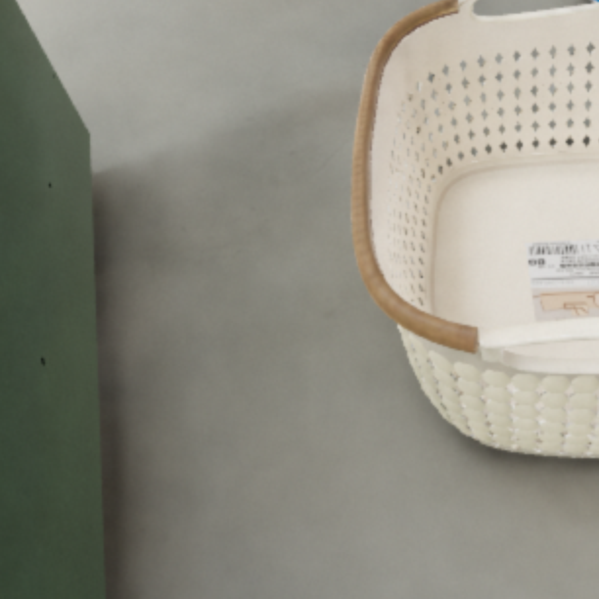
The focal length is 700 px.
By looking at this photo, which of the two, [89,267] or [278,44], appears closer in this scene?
[89,267]

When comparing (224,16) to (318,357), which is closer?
(318,357)

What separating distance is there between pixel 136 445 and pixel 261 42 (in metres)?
0.491

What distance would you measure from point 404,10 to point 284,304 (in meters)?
0.412

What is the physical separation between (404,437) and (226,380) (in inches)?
5.14

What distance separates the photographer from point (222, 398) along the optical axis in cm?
50.0

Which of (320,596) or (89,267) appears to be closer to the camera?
(320,596)

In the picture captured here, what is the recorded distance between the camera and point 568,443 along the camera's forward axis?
1.266 ft

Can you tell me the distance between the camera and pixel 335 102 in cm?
67.4

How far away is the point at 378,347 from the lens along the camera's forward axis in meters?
0.495

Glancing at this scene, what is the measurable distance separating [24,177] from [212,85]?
35.2 centimetres

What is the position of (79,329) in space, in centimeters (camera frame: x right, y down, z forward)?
(-14.4, 1.8, 46.2)

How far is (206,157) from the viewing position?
0.667m

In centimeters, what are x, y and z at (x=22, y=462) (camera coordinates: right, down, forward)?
(-12.7, 7.2, 33.4)

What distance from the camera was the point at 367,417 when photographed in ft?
1.530

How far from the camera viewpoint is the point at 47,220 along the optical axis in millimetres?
462

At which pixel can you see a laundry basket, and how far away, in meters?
[580, 363], 0.310 meters

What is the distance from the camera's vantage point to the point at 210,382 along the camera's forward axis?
0.510 metres
